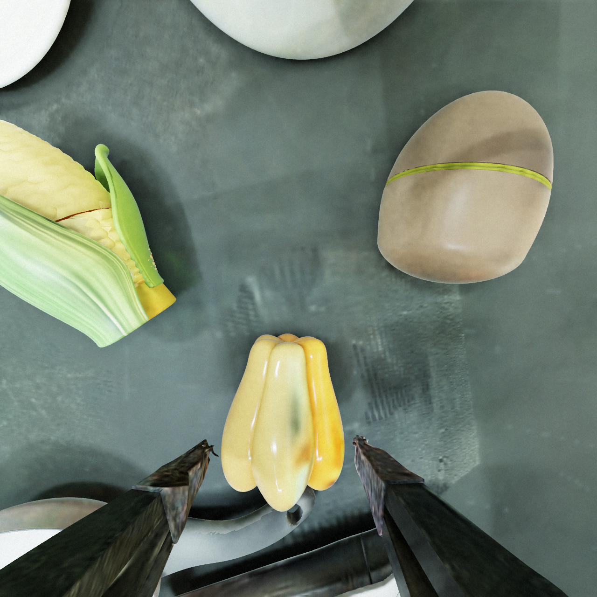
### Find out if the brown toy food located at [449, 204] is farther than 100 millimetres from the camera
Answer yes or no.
no

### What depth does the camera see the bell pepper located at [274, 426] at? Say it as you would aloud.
eighty-three millimetres

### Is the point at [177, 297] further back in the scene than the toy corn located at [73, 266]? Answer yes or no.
yes

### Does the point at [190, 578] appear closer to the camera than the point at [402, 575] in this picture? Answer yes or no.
no

